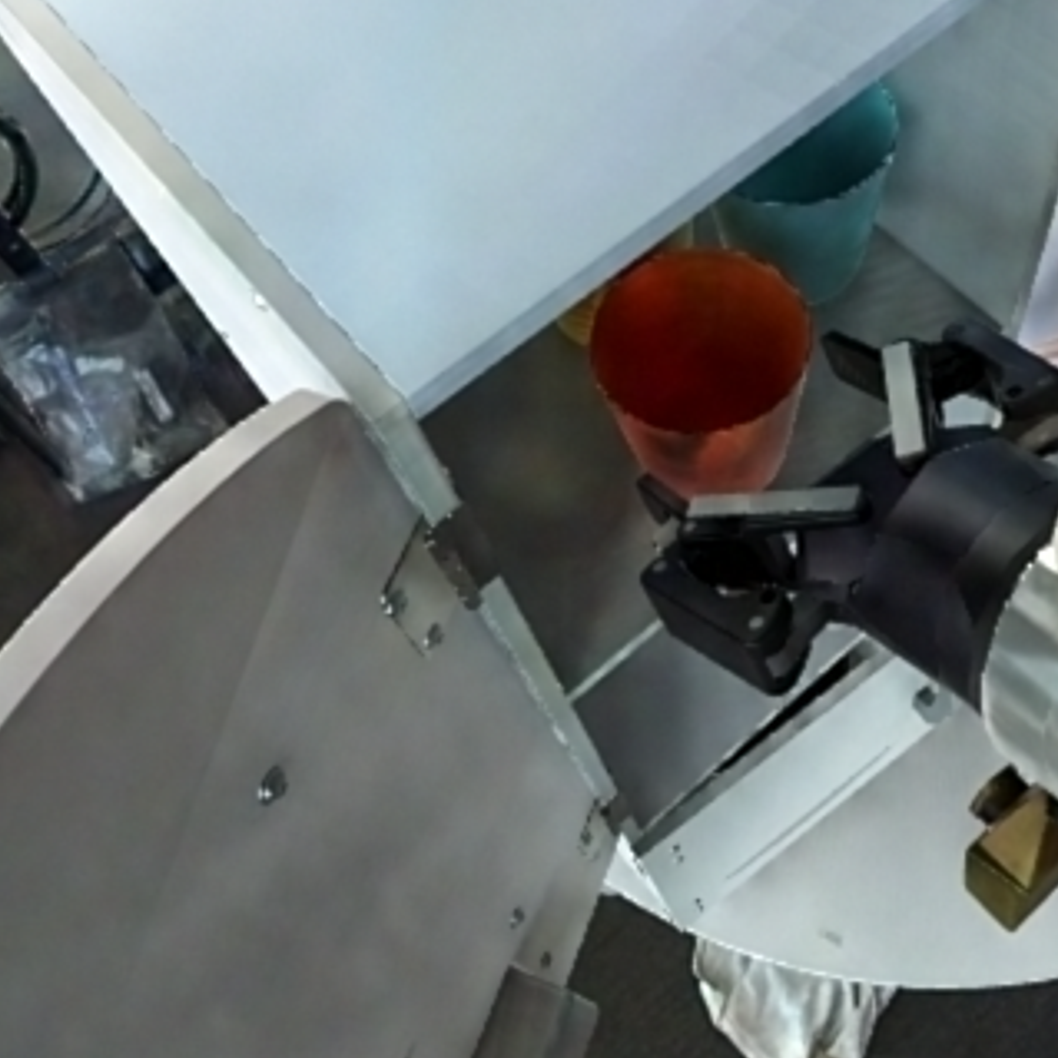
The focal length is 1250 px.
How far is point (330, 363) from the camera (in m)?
0.275
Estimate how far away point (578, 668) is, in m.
0.472
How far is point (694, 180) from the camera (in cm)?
29.2
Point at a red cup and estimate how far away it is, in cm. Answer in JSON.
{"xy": [691, 402], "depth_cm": 51.7}
